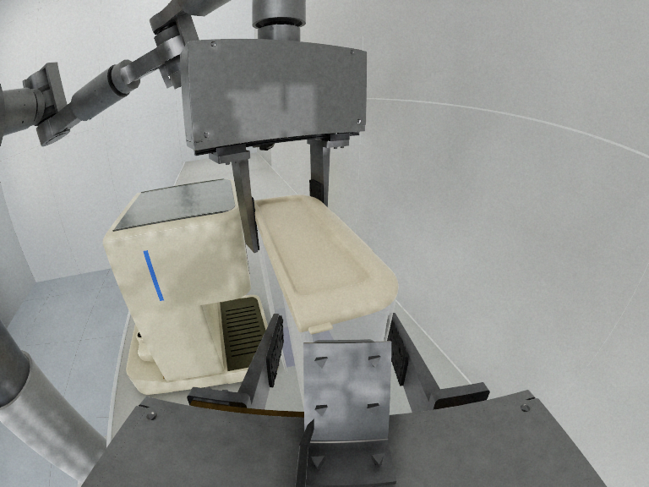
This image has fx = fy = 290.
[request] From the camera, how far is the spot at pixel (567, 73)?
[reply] 18.6 cm
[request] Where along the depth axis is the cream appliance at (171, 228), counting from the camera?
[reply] 28.4 cm
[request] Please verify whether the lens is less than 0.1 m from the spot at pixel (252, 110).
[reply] No
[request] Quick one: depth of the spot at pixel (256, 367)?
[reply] 13.4 cm
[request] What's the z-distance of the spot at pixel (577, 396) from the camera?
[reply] 21.6 cm
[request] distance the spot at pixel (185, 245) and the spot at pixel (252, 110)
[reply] 17.5 cm
